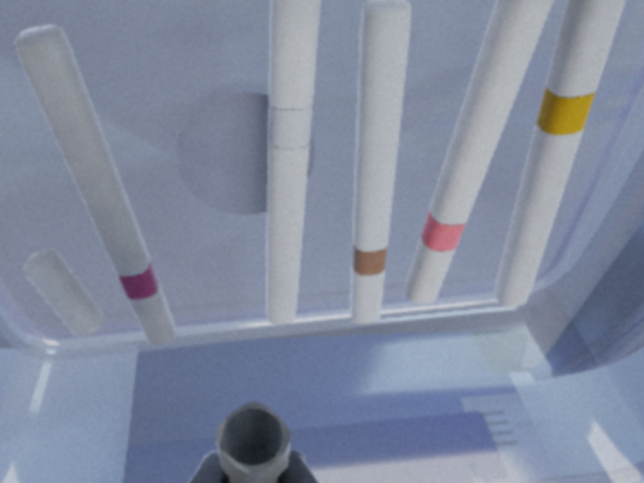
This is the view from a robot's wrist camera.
[request] From the camera's point of view, which is nearer: pixel (61, 287) or pixel (311, 4)?
[reply] pixel (311, 4)
[request] Compute the depth of the white marker near (284, 235) in camera coordinates. Report lengths in centimetres. Digits only.
[reply] 17
[request] If I'm looking through this camera, how far away is pixel (56, 130)? Report lengths in centimetres. Digits only.
[reply] 13
[request] Which lies at a shorter distance from the camera: pixel (544, 14) or pixel (378, 213)?
[reply] pixel (544, 14)
[request] What's the depth to pixel (432, 288)? Report lengths in centimetres. Digits only.
[reply] 20
[request] What is the distance between pixel (378, 213) and the white marker near (284, 235), measured point to point? Report lengths in centimetres. Digits only.
[reply] 3
